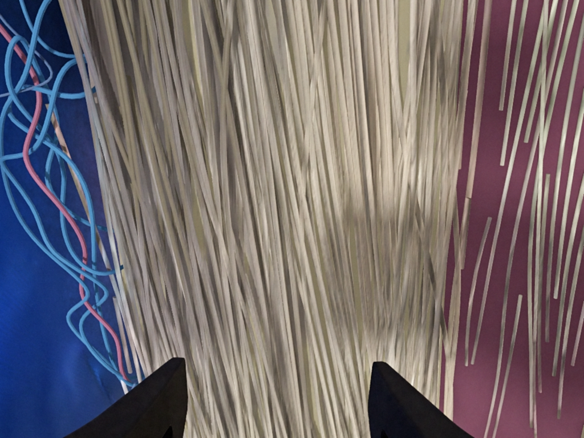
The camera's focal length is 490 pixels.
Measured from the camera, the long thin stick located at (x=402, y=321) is 0.244 m away.
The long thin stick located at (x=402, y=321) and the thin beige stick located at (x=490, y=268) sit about 0.050 m from each other.
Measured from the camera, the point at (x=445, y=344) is 0.251 m away.
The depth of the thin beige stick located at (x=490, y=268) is 0.236 m.
